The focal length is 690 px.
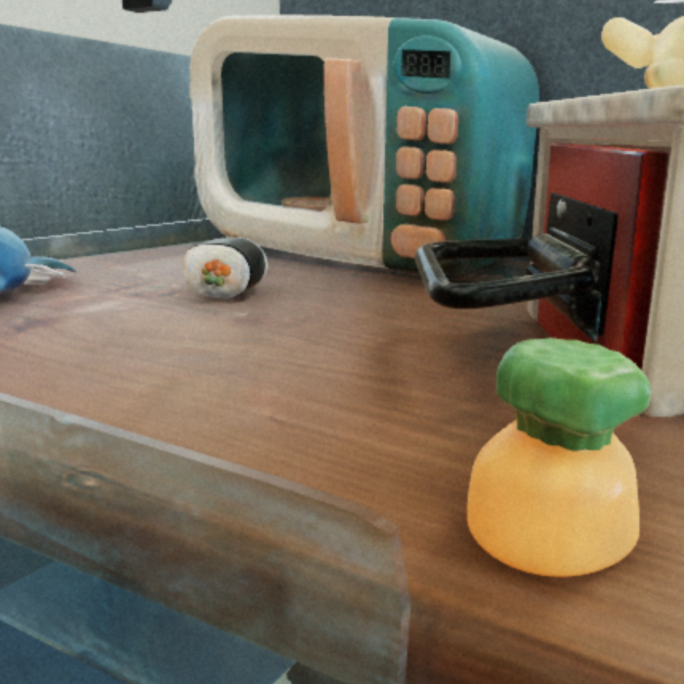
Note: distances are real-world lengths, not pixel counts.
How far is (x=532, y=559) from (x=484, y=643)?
0.82 inches

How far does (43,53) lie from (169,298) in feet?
0.85

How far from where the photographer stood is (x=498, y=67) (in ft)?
1.32

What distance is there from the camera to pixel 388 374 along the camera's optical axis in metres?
0.26

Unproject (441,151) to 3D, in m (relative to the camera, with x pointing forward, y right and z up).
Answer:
(0.404, 0.062, 0.109)

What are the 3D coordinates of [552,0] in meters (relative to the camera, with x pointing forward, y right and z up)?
(0.455, 0.145, 0.226)

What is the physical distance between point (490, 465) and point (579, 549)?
0.03 m

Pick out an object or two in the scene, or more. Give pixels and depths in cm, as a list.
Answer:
- orange green toy [565,500]: 12.9 cm

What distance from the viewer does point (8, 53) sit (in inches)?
20.25

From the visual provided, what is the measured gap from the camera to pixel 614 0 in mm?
431

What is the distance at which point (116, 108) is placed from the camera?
0.57 meters

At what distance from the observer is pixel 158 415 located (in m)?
0.22

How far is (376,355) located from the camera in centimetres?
27.9

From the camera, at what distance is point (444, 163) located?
0.40m
